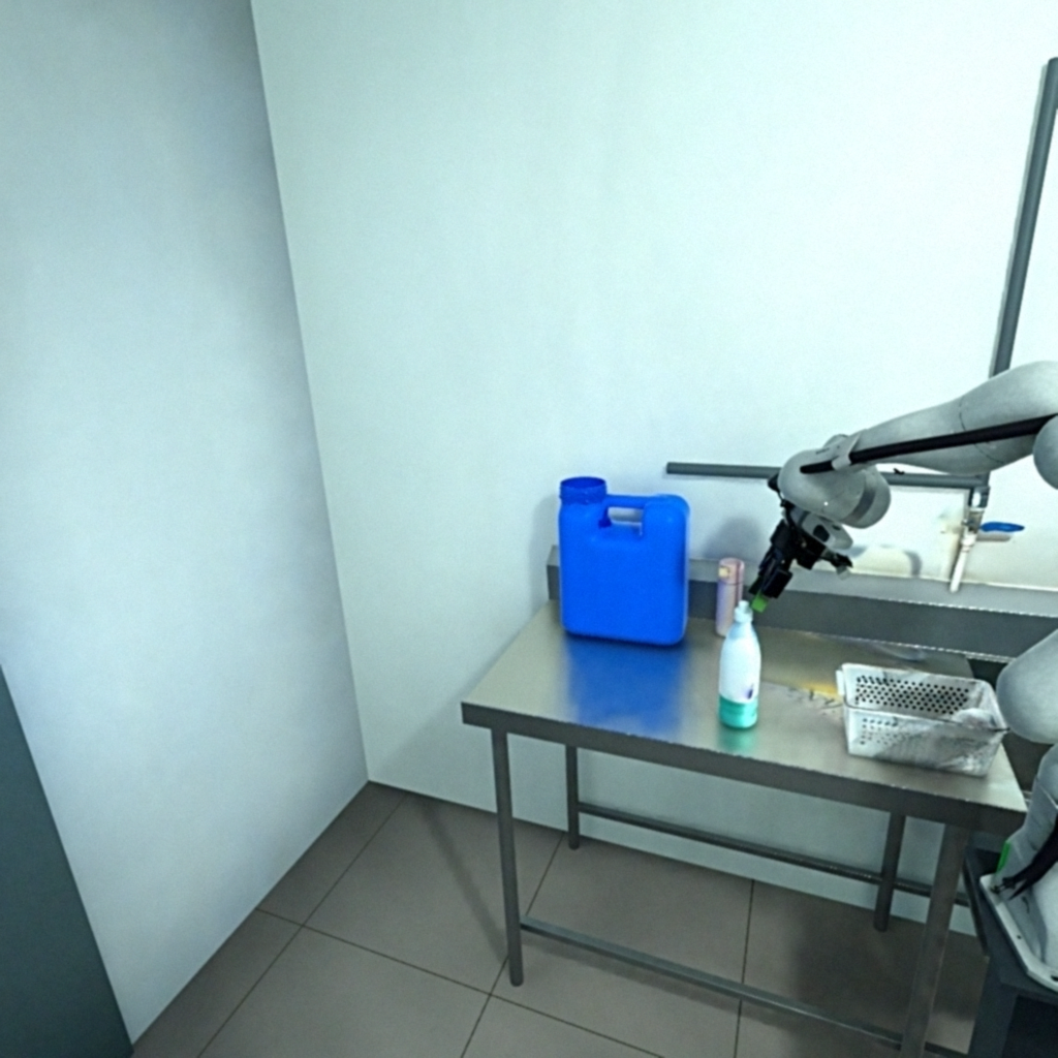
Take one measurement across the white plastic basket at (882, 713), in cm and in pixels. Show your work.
Actual size ≈ 18.7 cm
Opposite edges: (912, 764), (927, 673)
Size in pixels = √((927 − 912)² + (764 − 673)²) = 92 px
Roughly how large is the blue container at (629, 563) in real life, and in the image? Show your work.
Actual size ≈ 37.1 cm
Opposite edges: (620, 639), (625, 495)
Size in pixels = √((625 − 620)² + (639 − 495)²) = 144 px
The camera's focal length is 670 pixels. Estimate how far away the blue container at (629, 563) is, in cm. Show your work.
Distance = focal length × actual size / size in pixels = 670 × 37.1 / 144 = 172.6 cm
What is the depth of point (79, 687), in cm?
151.1
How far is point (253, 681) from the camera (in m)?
2.01
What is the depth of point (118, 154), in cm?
149.6
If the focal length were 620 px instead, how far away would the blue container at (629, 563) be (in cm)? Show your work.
Distance = focal length × actual size / size in pixels = 620 × 37.1 / 144 = 159.7 cm
